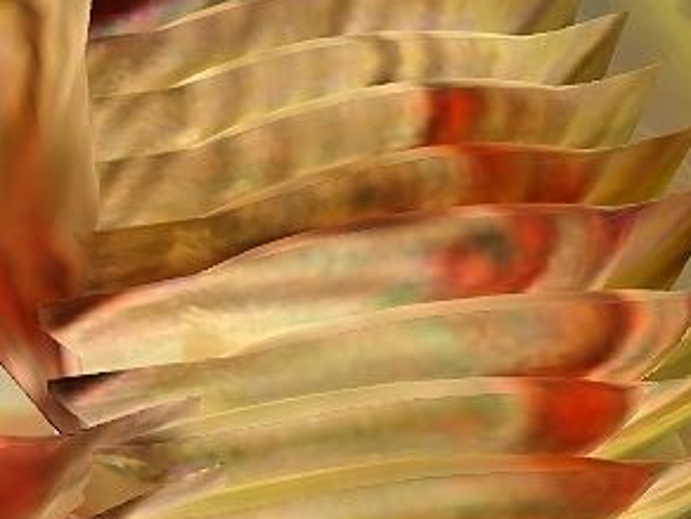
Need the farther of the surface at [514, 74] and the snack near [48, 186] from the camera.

When the surface at [514, 74] and the snack near [48, 186] are compared by camera distance, the farther is the surface at [514, 74].

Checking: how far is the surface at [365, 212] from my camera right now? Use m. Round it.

The surface at [365, 212] lies at roughly 0.23 metres from the camera.

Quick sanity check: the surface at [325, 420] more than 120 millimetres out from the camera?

yes

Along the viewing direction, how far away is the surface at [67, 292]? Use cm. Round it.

Relative to the camera, the surface at [67, 292] sits at a depth of 22 centimetres.

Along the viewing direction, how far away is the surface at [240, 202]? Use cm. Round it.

The surface at [240, 202] sits 23 centimetres from the camera.

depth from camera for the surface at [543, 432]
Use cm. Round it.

Looking through the camera, the surface at [543, 432] is about 20 centimetres away.

